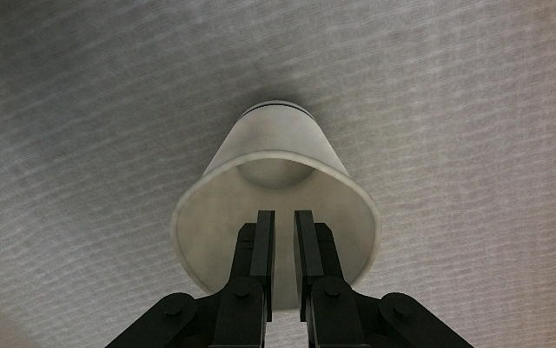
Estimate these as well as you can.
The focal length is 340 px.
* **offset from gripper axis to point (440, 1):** Right by 0.073 m, then up by 0.081 m.
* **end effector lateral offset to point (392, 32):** Right by 0.053 m.
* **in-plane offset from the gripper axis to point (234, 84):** Left by 0.025 m, then up by 0.042 m.
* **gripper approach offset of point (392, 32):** 0.072 m.
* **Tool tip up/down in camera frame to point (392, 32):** Up.
